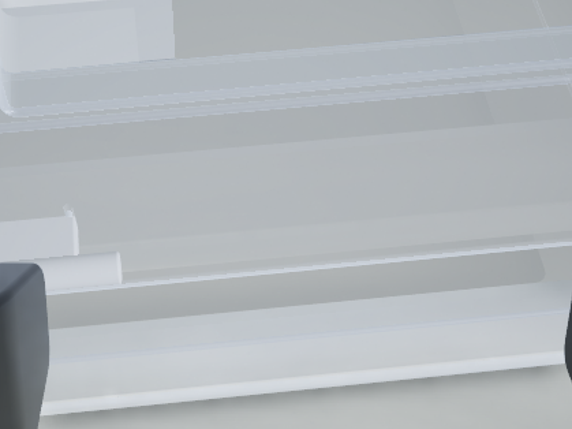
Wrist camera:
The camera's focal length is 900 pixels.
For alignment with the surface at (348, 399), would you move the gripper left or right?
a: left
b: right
b
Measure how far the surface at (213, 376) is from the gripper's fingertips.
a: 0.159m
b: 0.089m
a
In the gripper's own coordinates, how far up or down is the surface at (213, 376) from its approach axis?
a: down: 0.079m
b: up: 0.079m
a
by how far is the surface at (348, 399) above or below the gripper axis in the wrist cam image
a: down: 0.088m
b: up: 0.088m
a
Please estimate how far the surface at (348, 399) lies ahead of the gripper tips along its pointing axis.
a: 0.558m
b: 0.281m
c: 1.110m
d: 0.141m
d
